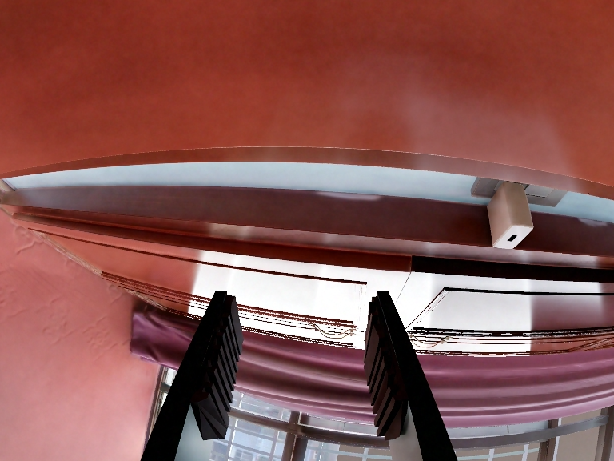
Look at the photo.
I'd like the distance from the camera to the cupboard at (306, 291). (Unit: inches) Roughly 19 in from the viewpoint.
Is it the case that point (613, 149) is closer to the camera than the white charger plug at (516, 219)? Yes.
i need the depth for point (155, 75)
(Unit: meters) Approximately 0.14 m.
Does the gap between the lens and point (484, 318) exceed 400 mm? Yes.
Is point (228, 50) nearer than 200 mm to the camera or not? Yes.
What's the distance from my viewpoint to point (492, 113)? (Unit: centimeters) It's roughly 13 cm from the lens.
